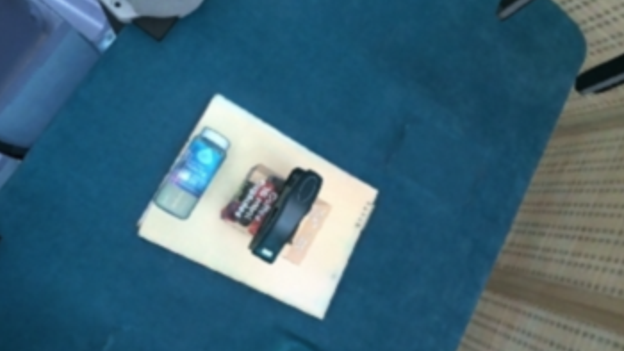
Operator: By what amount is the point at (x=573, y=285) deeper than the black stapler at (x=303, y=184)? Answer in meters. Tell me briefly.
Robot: The point at (x=573, y=285) is farther by 0.401 m.
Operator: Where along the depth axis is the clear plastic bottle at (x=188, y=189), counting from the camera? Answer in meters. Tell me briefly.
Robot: About 0.379 m.
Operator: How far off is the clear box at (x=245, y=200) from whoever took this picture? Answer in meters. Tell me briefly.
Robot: Maybe 0.388 m.
